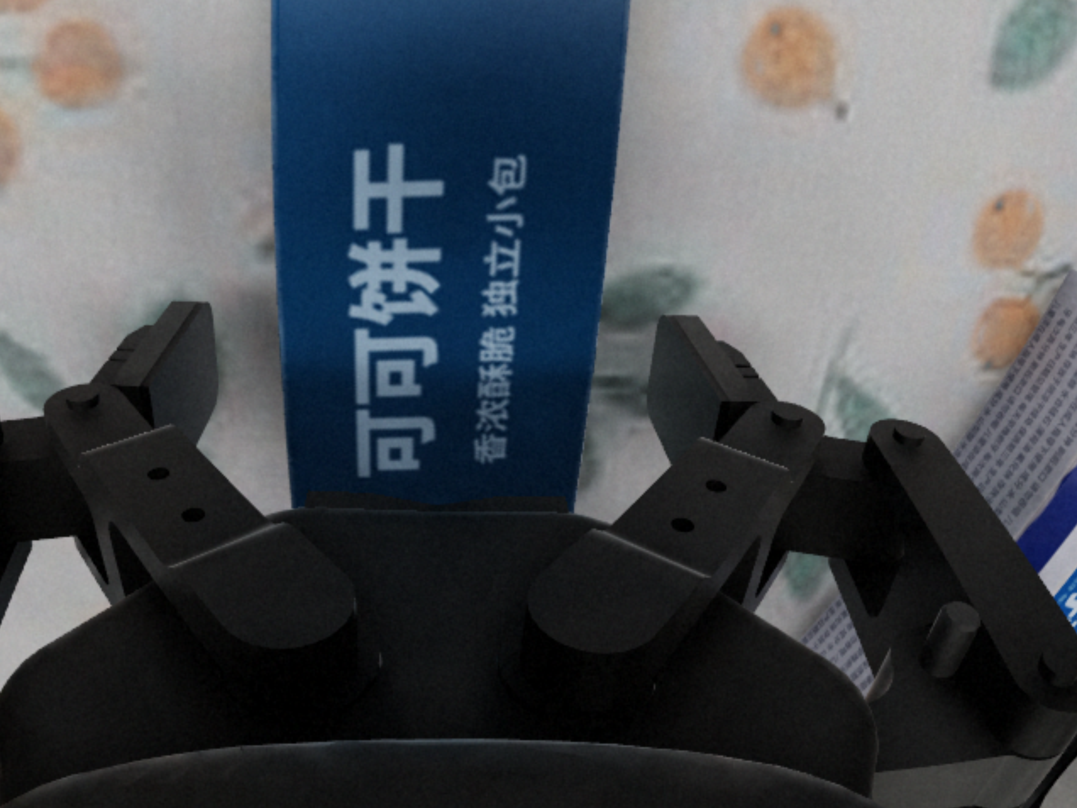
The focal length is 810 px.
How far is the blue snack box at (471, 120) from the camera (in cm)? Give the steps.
Physical span ≈ 5.0 cm
Edges: (271, 113), (619, 126)
Span in pixels = √((619 - 271)² + (126 - 113)²) = 348 px
Distance = focal length × physical span / span in pixels = 810 × 5.0 / 348 = 11.6 cm
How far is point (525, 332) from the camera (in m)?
0.124
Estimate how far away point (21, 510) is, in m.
0.100
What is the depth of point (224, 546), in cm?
7.0
